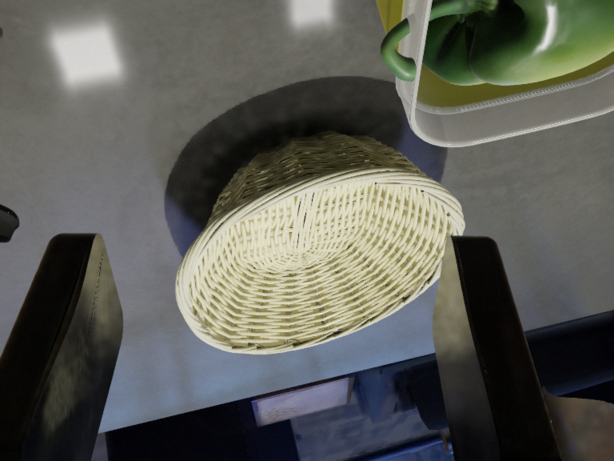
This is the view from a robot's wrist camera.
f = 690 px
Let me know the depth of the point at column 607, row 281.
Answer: Approx. 29.1 inches
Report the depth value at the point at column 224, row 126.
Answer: Approx. 13.3 inches
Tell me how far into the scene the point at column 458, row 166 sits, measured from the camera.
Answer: Approx. 17.0 inches
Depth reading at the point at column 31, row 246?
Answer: Approx. 15.2 inches
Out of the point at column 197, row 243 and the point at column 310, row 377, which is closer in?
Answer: The point at column 197, row 243
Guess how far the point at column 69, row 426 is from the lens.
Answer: Approx. 3.4 inches
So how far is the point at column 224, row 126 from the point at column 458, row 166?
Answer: Approx. 6.5 inches
